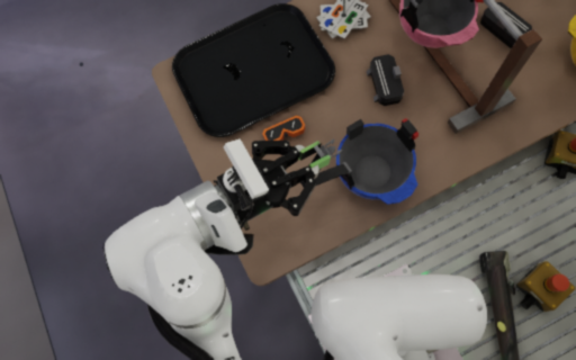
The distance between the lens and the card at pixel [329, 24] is 45.0 in.
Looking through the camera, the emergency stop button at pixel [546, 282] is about 38.8 in away.
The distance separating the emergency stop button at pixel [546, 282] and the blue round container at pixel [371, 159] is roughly 17.2 in.
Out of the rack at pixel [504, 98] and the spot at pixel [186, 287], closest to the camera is the spot at pixel [186, 287].
